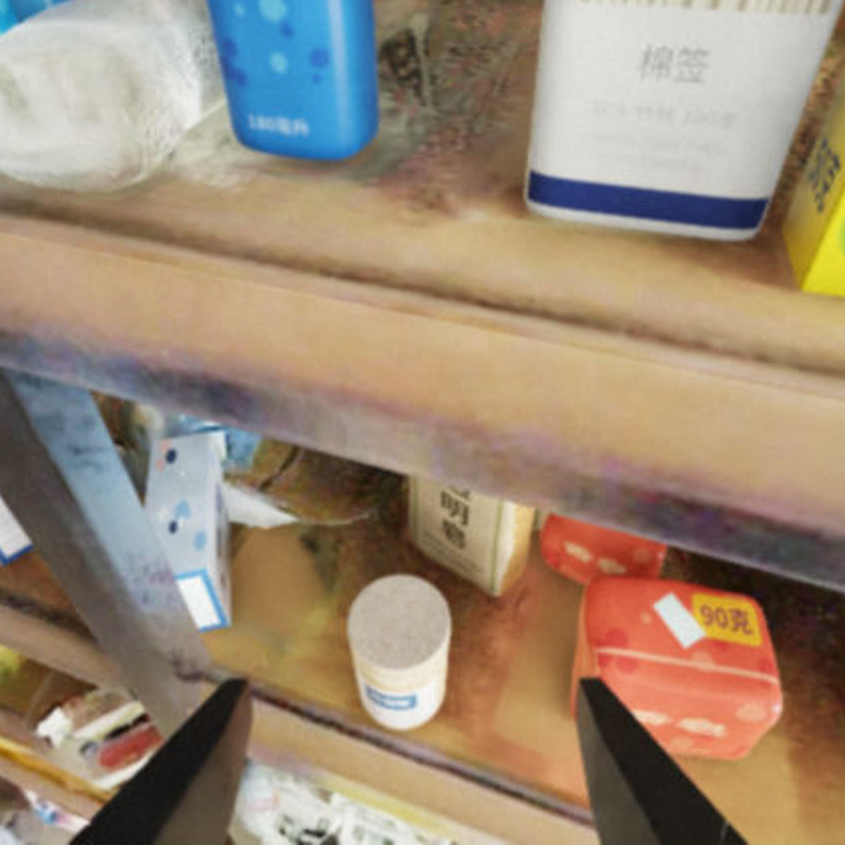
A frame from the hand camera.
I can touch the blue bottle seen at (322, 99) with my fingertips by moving 3 centimeters to the left, 11 centimeters up and 9 centimeters forward.
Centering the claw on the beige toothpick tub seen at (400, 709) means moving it 1 centimeter to the left and 16 centimeters down.
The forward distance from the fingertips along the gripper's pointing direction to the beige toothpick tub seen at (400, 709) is 14 centimeters.
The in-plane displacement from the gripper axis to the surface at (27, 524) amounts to 16 centimeters to the left and 5 centimeters down.
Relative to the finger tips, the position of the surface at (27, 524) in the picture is higher.
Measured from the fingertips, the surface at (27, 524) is 21 centimeters away.
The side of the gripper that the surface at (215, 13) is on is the left.
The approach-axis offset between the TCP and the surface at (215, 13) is 9 centimeters.
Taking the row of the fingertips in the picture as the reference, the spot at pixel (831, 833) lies below it.
